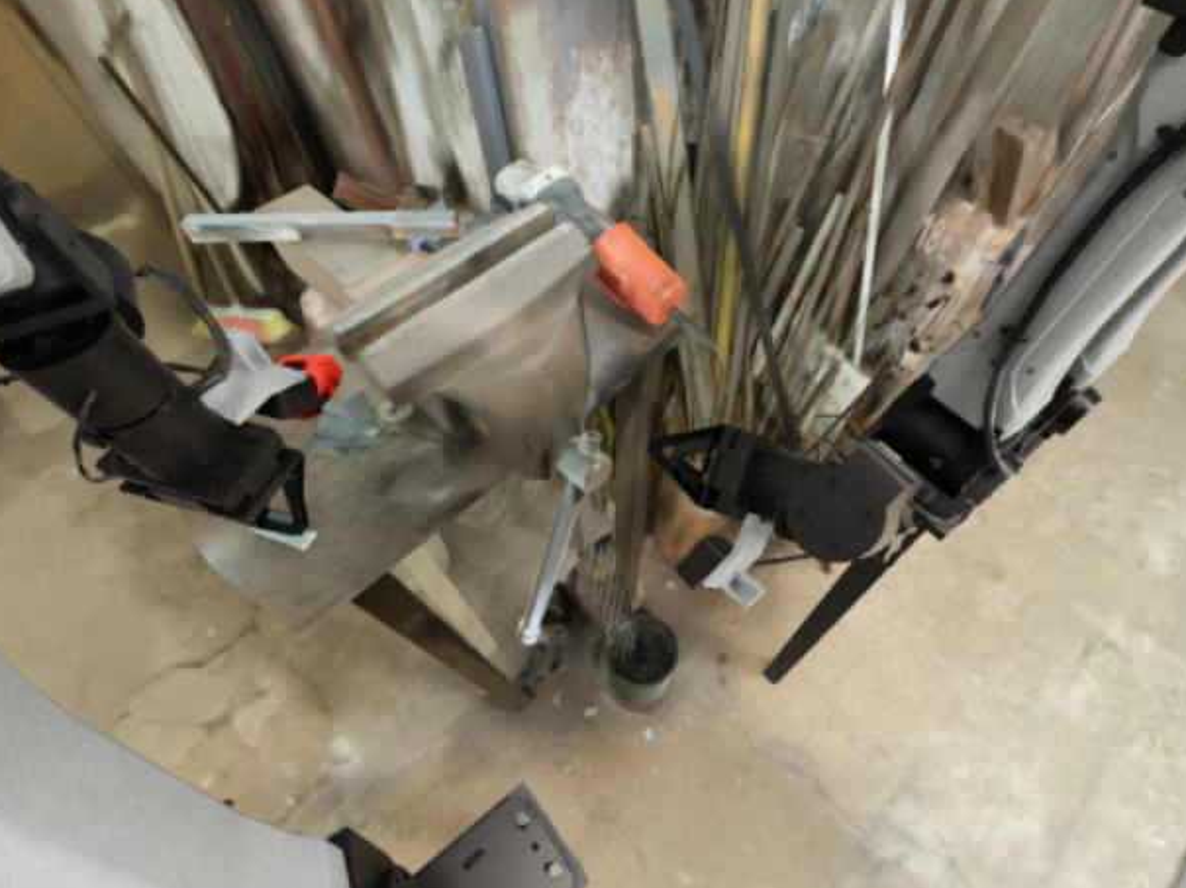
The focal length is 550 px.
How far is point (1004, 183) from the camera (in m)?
1.410
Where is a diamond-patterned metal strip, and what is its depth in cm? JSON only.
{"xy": [596, 565], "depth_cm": 110.0}
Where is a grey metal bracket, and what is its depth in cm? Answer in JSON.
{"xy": [359, 430], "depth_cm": 56.3}
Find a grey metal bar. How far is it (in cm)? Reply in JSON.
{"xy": [412, 220], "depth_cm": 54.6}
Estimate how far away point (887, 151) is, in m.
1.087
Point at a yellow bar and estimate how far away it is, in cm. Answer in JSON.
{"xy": [743, 130], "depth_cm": 77.6}
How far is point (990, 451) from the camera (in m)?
0.327
